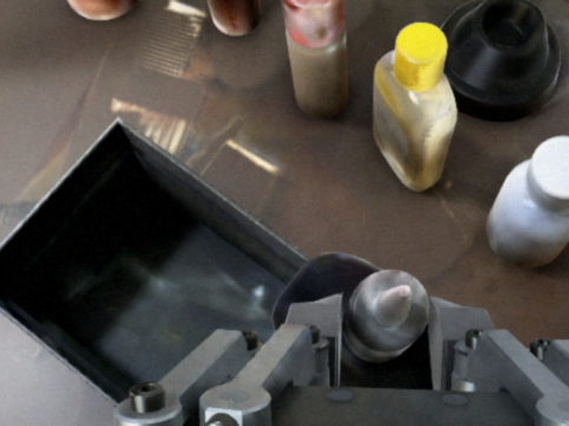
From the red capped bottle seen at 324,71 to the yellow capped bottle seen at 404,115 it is 2.5 inches.
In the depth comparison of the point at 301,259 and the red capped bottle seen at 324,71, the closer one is the point at 301,259.
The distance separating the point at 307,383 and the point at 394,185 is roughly 12.3 inches.
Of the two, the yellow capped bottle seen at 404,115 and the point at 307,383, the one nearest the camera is the point at 307,383.
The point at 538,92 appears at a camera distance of 17.8 inches.
